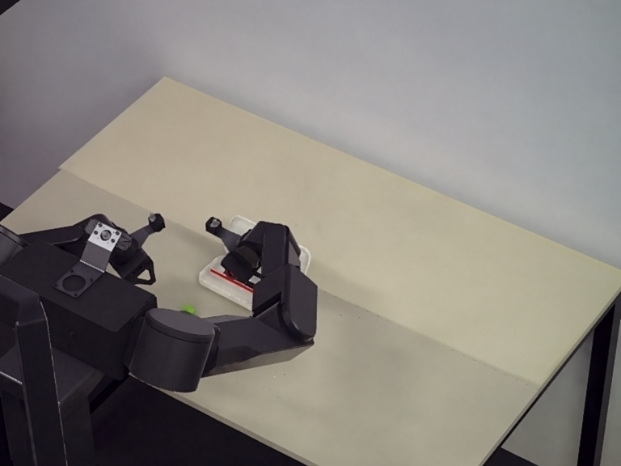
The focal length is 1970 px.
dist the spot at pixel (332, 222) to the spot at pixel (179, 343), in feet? approx. 3.3 feet
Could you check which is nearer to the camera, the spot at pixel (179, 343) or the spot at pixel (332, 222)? the spot at pixel (179, 343)
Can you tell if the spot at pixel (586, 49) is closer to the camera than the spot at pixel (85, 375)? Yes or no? no
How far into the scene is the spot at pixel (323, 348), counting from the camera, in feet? approx. 12.8 feet
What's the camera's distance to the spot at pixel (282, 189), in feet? approx. 14.0 feet
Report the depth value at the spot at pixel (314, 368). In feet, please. approx. 12.7 feet
